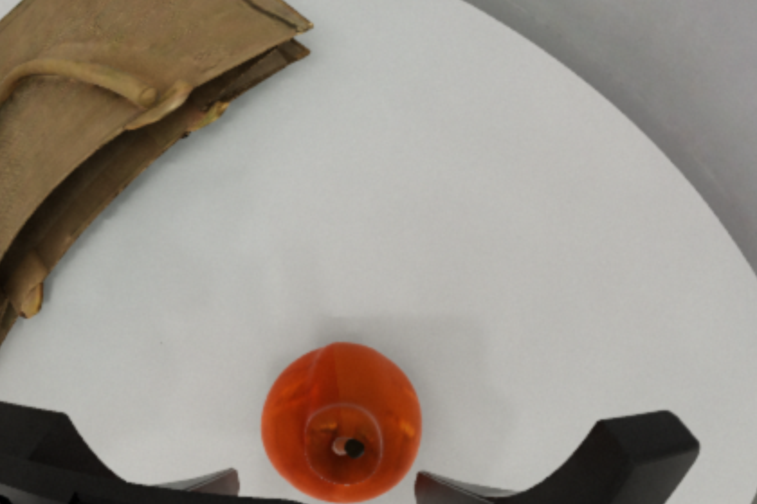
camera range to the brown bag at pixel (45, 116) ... 20 centimeters
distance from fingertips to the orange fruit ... 3 centimeters
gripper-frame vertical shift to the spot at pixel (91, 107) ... up by 16 centimeters
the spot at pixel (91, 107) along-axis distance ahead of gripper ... 13 centimeters
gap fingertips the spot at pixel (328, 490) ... 2 centimeters
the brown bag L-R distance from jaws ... left by 19 centimeters
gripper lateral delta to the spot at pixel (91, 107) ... left by 15 centimeters
